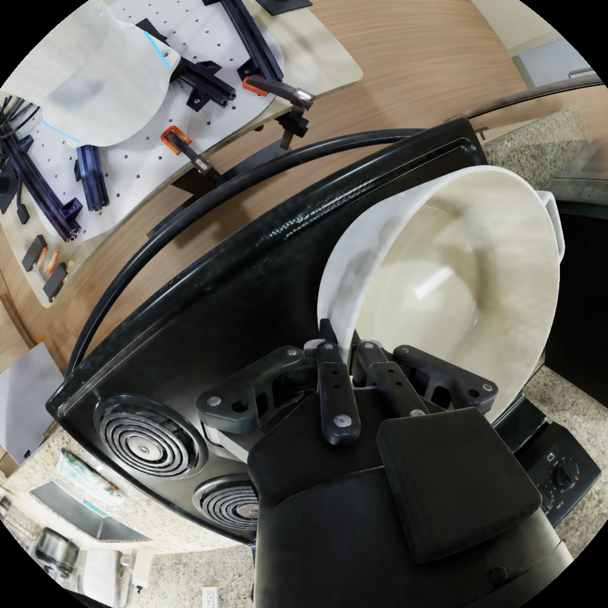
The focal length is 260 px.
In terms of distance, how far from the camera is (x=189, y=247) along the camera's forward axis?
1.065 m

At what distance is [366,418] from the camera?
83 millimetres

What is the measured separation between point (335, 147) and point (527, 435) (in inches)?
24.98

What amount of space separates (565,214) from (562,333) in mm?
291

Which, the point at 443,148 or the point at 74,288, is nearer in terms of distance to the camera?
the point at 443,148

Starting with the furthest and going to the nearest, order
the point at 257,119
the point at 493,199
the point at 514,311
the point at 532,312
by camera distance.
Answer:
1. the point at 257,119
2. the point at 514,311
3. the point at 532,312
4. the point at 493,199

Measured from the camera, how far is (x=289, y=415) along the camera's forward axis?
8.5cm

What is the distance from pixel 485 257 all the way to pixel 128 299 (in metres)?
1.374

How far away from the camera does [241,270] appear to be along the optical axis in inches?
9.67

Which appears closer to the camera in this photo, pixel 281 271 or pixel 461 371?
pixel 461 371

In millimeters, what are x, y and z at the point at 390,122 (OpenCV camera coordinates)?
(435, -913, 1017)

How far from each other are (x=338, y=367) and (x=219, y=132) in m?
0.332

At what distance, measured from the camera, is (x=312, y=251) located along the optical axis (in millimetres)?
251

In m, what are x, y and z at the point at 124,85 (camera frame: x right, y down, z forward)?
(-0.178, -0.217, 0.142)

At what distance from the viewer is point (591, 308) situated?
0.266m

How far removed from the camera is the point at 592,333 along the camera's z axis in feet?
0.912

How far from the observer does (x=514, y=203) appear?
15.4cm
